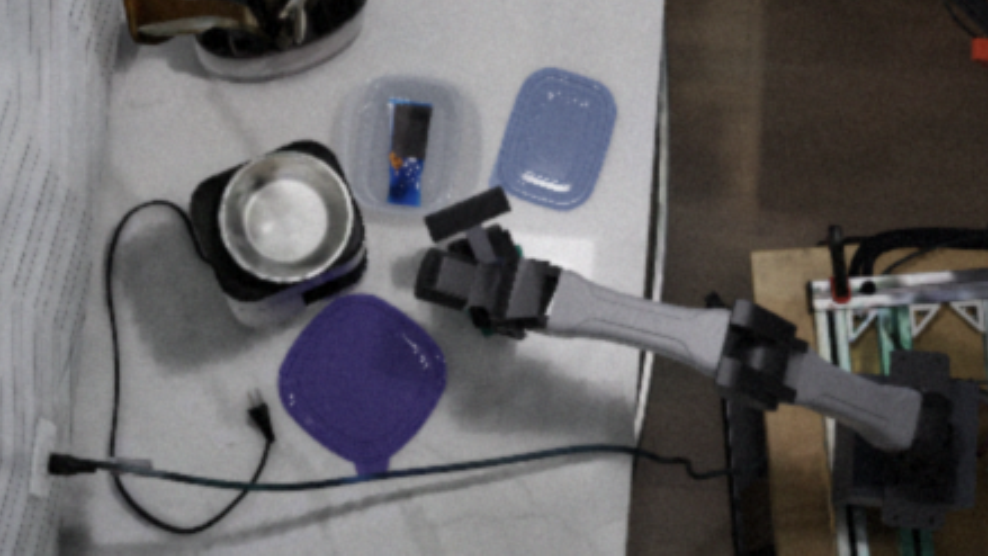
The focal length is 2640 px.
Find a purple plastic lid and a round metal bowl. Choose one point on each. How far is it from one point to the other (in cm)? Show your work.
Purple plastic lid: pixel (381, 354), depth ≈ 299.7 cm
Round metal bowl: pixel (277, 194), depth ≈ 278.7 cm
Gap in the image plane ≈ 22.1 cm
Depth gap = 299.7 - 278.7 = 21.0 cm
Total distance = √(gap in the image plane² + depth gap²) = √(22.1² + 21.0²) = 30.5 cm
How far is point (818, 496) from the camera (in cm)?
316.3
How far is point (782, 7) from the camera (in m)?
4.047
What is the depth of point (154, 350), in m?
2.996
